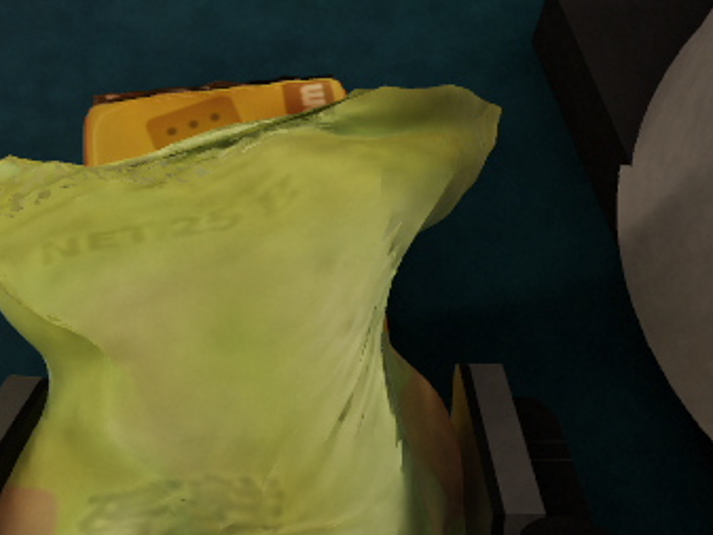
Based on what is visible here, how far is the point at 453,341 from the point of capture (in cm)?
27.1

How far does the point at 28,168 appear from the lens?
0.567 feet

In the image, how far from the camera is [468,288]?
276 mm

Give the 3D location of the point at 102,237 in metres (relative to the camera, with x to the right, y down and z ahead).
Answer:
(-0.035, -0.004, 0.160)

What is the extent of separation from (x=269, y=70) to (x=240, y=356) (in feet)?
0.518

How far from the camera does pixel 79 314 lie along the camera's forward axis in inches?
6.00

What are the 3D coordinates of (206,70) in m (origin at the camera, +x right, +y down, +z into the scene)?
(-0.038, -0.050, 0.295)

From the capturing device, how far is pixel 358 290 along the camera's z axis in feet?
0.500

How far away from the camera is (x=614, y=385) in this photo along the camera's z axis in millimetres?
269

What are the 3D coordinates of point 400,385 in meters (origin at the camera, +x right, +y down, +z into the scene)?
(0.006, 0.017, 0.170)

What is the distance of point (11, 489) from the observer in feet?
0.509

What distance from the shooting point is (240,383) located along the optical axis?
14.9 cm

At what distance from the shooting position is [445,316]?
27.3 centimetres
